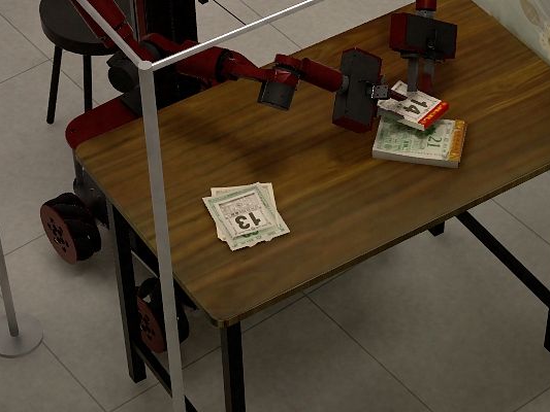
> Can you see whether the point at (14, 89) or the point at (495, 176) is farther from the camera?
The point at (14, 89).
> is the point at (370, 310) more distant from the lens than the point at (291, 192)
Yes.
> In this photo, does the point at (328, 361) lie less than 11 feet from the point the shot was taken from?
No.
